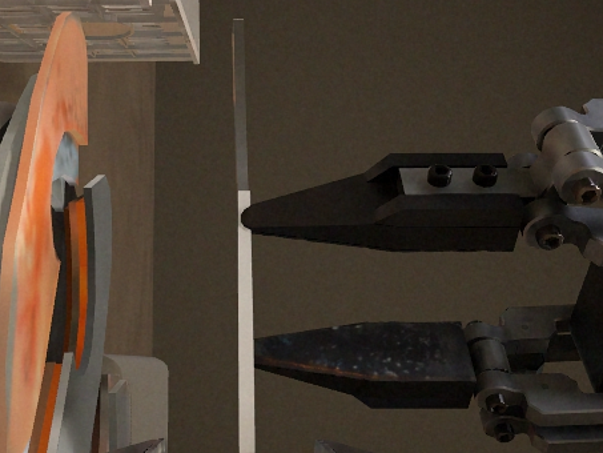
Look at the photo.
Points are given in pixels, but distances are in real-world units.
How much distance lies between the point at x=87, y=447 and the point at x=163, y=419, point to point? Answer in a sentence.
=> Measured point to point, the point at x=87, y=447 and the point at x=163, y=419 are 56.5 centimeters apart.
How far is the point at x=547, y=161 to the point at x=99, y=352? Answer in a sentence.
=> The point at x=547, y=161 and the point at x=99, y=352 are 18.9 centimeters apart.
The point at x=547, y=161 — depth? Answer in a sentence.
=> Judging by eye, the point at x=547, y=161 is 18.7 centimeters from the camera.
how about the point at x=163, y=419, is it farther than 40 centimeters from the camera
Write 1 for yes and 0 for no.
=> 1
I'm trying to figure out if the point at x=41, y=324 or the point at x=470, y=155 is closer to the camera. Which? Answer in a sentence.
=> When the point at x=41, y=324 and the point at x=470, y=155 are compared by distance to the camera, the closer is the point at x=470, y=155.
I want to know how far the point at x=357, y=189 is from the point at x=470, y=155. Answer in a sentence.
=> Measured in 3D, the distance from the point at x=357, y=189 to the point at x=470, y=155 is 2.7 centimeters.
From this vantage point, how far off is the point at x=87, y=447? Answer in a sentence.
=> The scene depth at the point at x=87, y=447 is 28.6 centimeters.
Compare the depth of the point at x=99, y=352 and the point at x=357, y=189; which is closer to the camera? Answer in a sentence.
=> Comparing how far the point at x=99, y=352 and the point at x=357, y=189 are from the camera, the nearer is the point at x=357, y=189.
